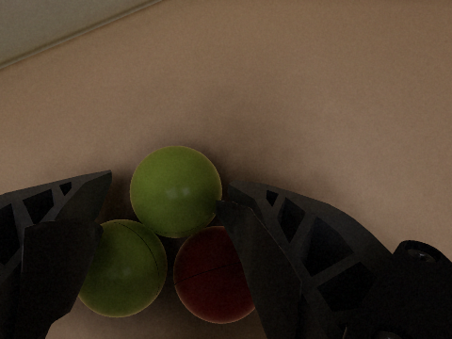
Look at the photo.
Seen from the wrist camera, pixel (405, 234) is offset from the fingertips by 10.1 centimetres right.
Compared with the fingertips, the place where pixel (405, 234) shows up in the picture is lower.
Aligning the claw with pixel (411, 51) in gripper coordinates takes 10.9 centimetres right and 4.3 centimetres up.
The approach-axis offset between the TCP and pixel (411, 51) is 5.6 centimetres.
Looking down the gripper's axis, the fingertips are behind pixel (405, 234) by 1.5 centimetres.
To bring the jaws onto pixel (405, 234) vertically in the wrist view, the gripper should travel 2.8 centimetres down.
